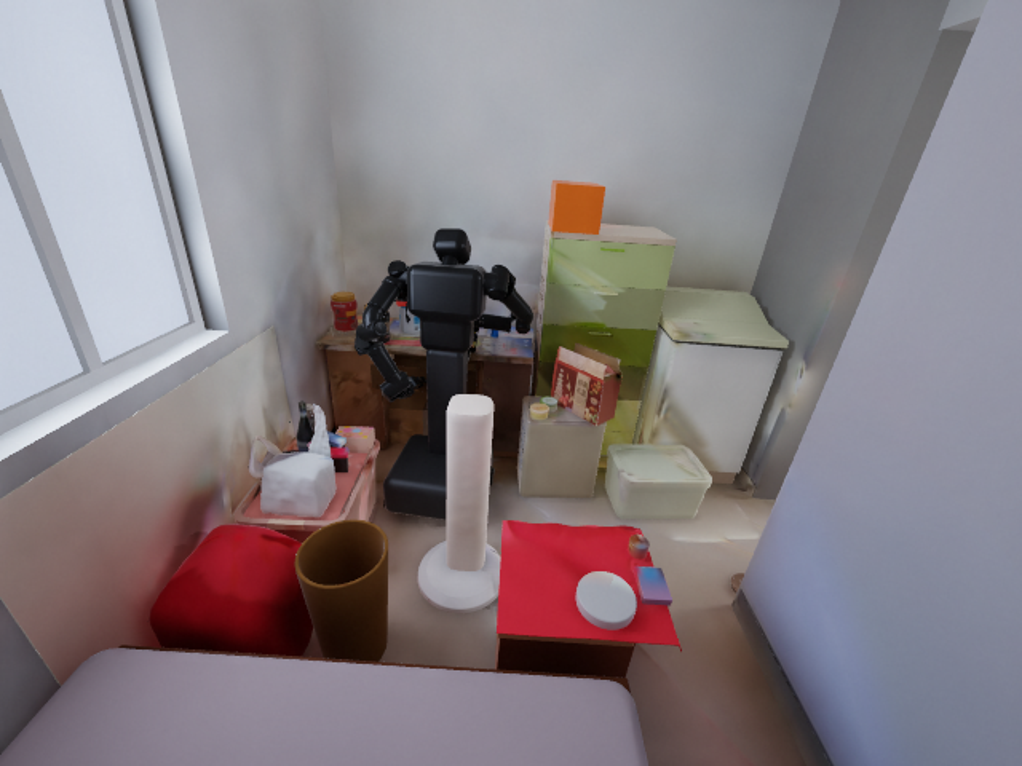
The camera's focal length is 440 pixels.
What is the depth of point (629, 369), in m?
2.481
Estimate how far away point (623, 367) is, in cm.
247.5
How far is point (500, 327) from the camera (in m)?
2.225
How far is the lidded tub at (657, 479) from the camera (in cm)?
221.2
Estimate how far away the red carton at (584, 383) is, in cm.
224.5
